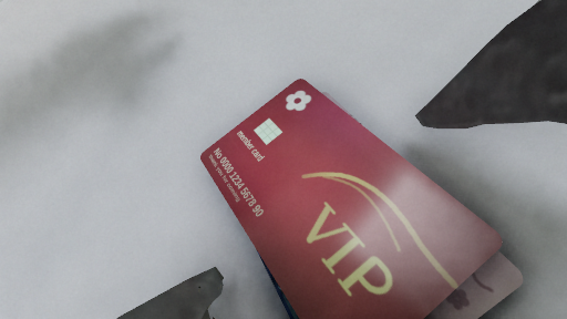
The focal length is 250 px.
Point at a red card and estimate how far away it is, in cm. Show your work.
Position in the image: (317, 193)
Edge pixels: (250, 115), (431, 311)
Apparent size = √((431 - 250)² + (311 - 115)²) = 267 px
Physical size ≈ 8.4 cm
Depth = focal length · physical size / apparent size = 250 · 8.4 / 267 = 7.9 cm
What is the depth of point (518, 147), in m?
0.08
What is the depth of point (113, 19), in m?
0.21
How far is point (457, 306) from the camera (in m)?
0.06
